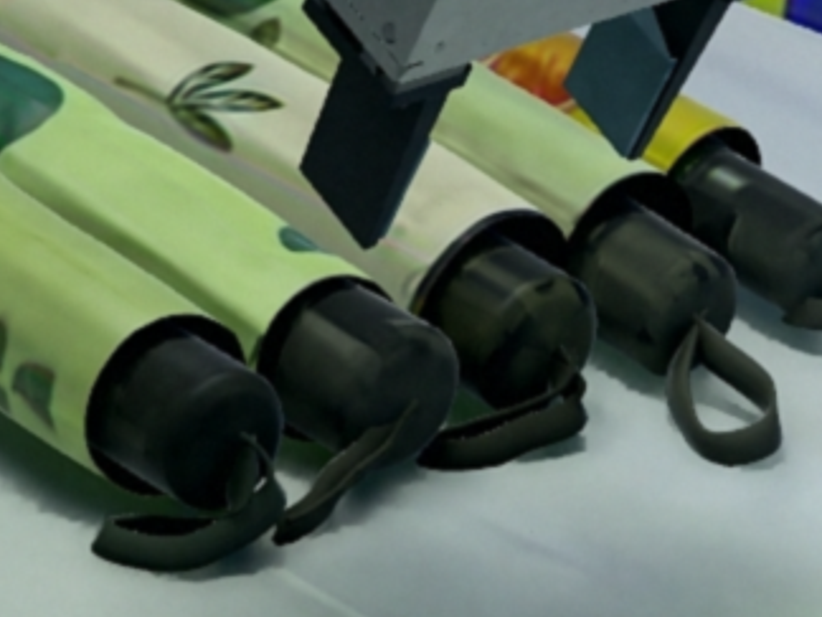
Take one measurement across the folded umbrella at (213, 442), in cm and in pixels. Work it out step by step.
Real size ≈ 5.0 cm
Edges: (99, 449), (281, 438)
Apparent size = √((281 − 99)² + (449 − 438)²) = 182 px
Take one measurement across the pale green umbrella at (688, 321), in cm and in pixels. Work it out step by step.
Real size ≈ 3.9 cm
Edges: (637, 365), (737, 281)
Apparent size = √((737 − 637)² + (365 − 281)²) = 131 px
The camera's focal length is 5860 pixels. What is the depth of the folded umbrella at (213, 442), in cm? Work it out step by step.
Distance from the camera = focal length × real size ÷ apparent size = 5860 × 5.0 ÷ 182 = 161.0 cm
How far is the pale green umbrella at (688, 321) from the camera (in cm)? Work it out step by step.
Distance from the camera = focal length × real size ÷ apparent size = 5860 × 3.9 ÷ 131 = 174.5 cm
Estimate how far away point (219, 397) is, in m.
1.552
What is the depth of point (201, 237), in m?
1.627
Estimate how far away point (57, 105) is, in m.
1.685
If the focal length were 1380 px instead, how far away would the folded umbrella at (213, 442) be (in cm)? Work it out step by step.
Distance from the camera = focal length × real size ÷ apparent size = 1380 × 5.0 ÷ 182 = 37.9 cm
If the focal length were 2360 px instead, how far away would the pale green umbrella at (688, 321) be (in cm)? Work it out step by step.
Distance from the camera = focal length × real size ÷ apparent size = 2360 × 3.9 ÷ 131 = 70.3 cm
